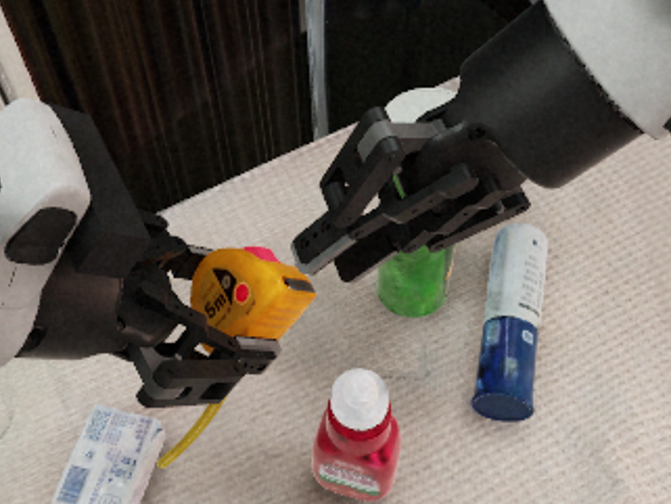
**Question:** Find the distance between the red bottle at (x=364, y=467) and the camera.
(A) 38.5 centimetres (B) 108.8 centimetres (C) 54.4 centimetres (D) 77.0 centimetres
**Answer:** C

**Question:** closer one? the spot at (x=511, y=266) / the yellow tape measure at (x=253, y=277)
(A) the yellow tape measure at (x=253, y=277) (B) the spot at (x=511, y=266)
**Answer:** A

**Question:** In this picture, how far from the camera is the spot at (x=381, y=243)?
(A) 122.6 centimetres (B) 43.9 centimetres (C) 204.8 centimetres (D) 73.3 centimetres
**Answer:** B

**Question:** camera to the spot at (x=247, y=258) distance pls
(A) 46.5 centimetres (B) 169.6 centimetres (C) 324.0 centimetres (D) 88.8 centimetres
**Answer:** A

**Question:** Depth of the spot at (x=481, y=97) from the viewer?
(A) 55.6 centimetres (B) 87.9 centimetres (C) 22.2 centimetres (D) 35.1 centimetres
**Answer:** D

**Question:** What distance separates the spot at (x=333, y=170) from the camera?
(A) 22.6 centimetres (B) 37.9 centimetres
**Answer:** B

**Question:** how far away is the spot at (x=381, y=243) from the red bottle at (x=364, y=467)
(A) 40.1 centimetres (B) 18.6 centimetres
**Answer:** B

